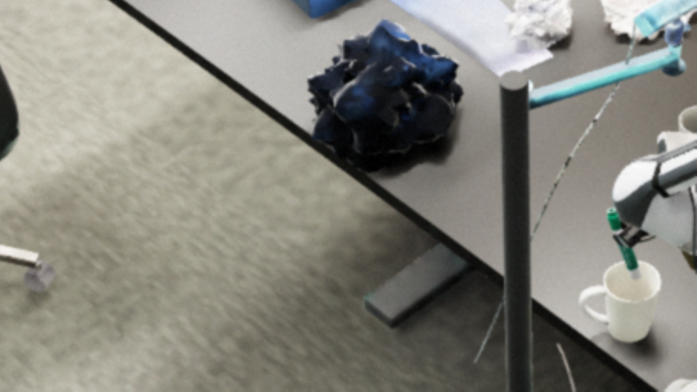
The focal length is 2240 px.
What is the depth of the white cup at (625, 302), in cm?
353.7
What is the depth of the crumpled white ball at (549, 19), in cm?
404.6
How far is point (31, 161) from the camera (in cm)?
489.4
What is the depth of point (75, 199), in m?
4.802
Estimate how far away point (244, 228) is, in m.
4.716
